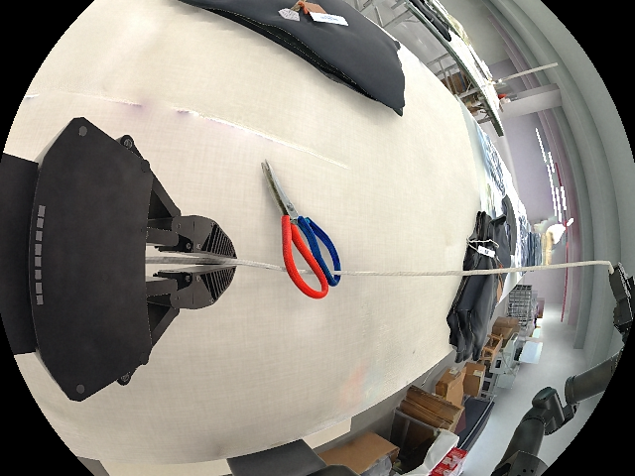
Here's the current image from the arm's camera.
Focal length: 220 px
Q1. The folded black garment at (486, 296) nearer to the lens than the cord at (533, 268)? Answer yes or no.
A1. no

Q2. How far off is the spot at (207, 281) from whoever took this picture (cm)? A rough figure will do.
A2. 13

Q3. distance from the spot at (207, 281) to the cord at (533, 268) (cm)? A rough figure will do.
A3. 37

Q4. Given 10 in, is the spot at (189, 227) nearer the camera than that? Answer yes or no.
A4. yes

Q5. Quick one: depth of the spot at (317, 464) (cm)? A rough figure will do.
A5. 27

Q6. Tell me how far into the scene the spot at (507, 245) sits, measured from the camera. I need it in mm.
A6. 767

